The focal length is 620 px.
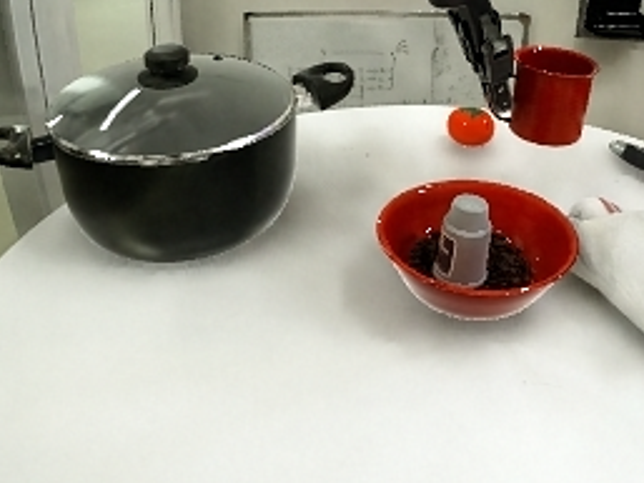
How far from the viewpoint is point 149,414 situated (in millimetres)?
405

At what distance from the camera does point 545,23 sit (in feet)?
5.96

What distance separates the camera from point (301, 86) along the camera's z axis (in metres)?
0.62

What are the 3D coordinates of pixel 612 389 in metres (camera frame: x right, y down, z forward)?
(0.205, 0.111, 0.403)

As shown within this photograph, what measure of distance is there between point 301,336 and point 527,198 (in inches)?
9.08

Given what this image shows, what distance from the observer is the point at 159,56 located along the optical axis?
0.53 m

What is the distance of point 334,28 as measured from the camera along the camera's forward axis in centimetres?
183.0

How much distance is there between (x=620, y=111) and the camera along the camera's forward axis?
1996 millimetres

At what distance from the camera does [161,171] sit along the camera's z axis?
477 mm

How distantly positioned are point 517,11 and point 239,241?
1.60m

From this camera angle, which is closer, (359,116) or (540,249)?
(540,249)

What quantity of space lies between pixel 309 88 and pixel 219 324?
0.902 feet

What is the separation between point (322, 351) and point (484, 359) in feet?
0.39

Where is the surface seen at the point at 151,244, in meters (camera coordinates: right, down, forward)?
(-0.146, 0.004, 0.518)

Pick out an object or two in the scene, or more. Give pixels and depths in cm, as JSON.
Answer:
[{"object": "red bowl", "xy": [537, 233], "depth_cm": 51.6}, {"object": "red mug", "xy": [545, 106], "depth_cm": 56.4}, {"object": "white towel", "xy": [637, 249], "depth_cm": 45.7}, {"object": "grey plastic bottle", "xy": [452, 266], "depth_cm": 48.2}, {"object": "glass pot lid", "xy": [189, 106], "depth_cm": 51.7}, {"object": "black pot", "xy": [159, 201], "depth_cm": 49.2}]

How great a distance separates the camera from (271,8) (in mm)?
1793

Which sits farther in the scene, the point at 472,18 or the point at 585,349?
the point at 472,18

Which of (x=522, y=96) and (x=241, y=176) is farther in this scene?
(x=522, y=96)
